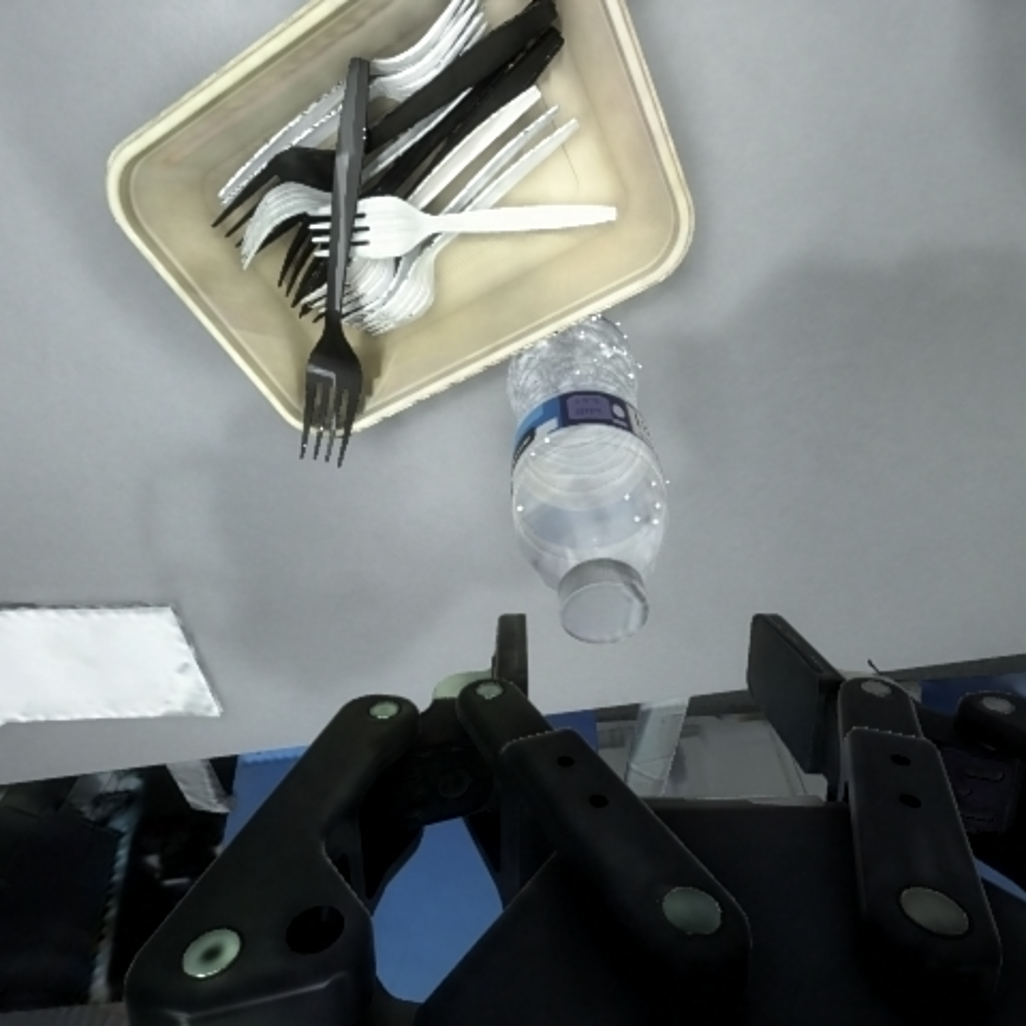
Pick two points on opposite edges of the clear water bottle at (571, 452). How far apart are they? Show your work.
Physical span ≈ 5.7 cm
Edges: (511, 460), (653, 443)
Span in pixels = √((653 - 511)² + (460 - 443)²) = 143 px
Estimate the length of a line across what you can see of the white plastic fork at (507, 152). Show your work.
Physical span ≈ 7.0 cm
Edges: (443, 215), (557, 104)
Span in pixels = √((557 - 443)² + (215 - 104)²) = 159 px
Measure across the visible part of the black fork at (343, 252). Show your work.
Physical span ≈ 17.8 cm
Edges: (328, 461), (358, 58)
Span in pixels = √((358 - 328)² + (461 - 58)²) = 404 px
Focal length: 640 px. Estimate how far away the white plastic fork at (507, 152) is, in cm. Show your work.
Distance = focal length · physical span / span in pixels = 640 · 7.0 / 159 = 28.2 cm
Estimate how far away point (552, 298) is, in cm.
31.0
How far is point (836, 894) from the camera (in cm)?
7.6
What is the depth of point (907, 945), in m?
0.063
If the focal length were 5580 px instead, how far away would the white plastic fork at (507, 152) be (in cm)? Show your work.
Distance = focal length · physical span / span in pixels = 5580 · 7.0 / 159 = 245.7 cm
